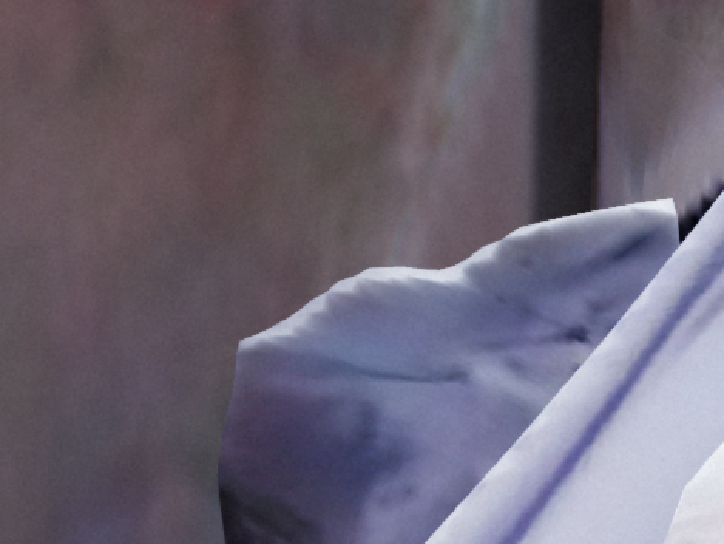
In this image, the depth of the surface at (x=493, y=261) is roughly 38.3 inches.
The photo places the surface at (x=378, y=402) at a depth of 34.4 inches.
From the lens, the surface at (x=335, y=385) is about 34.7 inches away.
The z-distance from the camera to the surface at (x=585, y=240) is 38.8 inches.
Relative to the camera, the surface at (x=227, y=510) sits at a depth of 34.2 inches.
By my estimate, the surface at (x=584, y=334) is 37.6 inches from the camera.
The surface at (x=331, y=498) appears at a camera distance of 33.7 inches.
